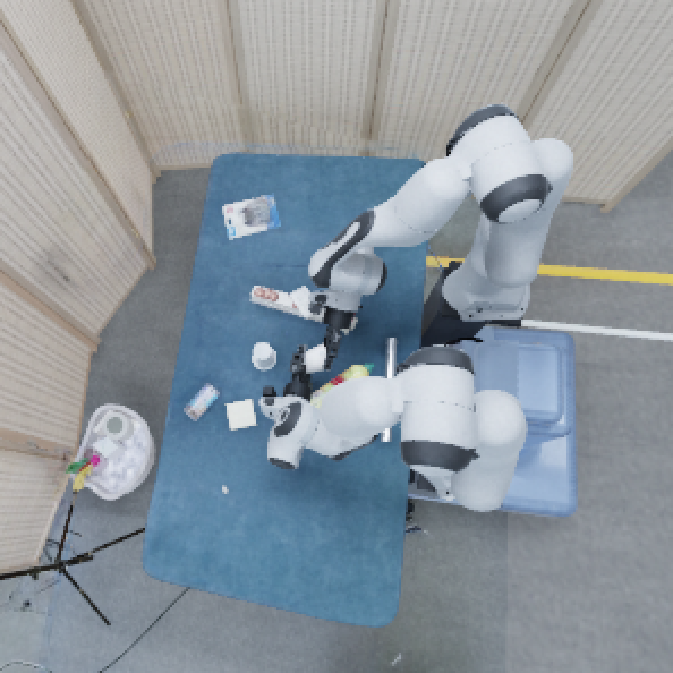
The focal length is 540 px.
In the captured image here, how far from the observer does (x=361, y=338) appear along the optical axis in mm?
1679

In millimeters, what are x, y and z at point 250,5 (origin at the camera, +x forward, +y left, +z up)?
(1839, 307, 1084)

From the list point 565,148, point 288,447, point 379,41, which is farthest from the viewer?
point 379,41

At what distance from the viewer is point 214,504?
58.87 inches

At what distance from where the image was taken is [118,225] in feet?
6.782

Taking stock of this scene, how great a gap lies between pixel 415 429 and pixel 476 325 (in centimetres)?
91.0

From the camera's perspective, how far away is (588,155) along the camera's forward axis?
237.0 centimetres

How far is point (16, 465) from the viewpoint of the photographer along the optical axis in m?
1.690

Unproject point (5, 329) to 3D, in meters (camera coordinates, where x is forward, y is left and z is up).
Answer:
(1.585, 1.102, 0.021)

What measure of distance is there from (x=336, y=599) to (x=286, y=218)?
3.756ft

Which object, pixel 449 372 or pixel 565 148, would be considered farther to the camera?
pixel 565 148

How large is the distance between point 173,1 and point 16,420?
1528mm

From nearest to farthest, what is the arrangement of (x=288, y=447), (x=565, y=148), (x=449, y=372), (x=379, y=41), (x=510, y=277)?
1. (x=449, y=372)
2. (x=565, y=148)
3. (x=288, y=447)
4. (x=510, y=277)
5. (x=379, y=41)

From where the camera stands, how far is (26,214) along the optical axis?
155.0 cm

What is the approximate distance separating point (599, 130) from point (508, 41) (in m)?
0.534

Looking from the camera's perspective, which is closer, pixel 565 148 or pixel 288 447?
pixel 565 148

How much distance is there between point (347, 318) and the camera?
1462mm

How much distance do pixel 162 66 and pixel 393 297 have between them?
1279mm

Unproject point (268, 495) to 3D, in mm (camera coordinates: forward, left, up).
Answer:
(1517, 203, -460)

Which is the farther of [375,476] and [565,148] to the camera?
[375,476]

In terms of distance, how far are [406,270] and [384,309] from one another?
0.139 m

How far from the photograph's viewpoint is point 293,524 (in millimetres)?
1497

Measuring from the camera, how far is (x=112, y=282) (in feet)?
7.312
